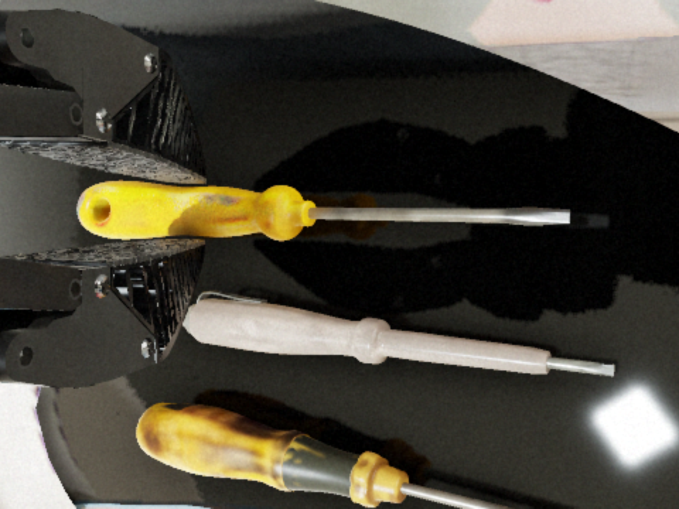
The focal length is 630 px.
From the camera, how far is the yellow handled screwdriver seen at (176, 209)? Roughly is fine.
7 inches
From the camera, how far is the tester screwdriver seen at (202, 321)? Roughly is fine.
8 inches
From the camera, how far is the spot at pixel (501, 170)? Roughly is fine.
6 inches
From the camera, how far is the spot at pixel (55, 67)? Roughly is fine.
5 inches
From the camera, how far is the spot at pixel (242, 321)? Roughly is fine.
8 inches
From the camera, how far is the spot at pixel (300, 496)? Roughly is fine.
8 inches
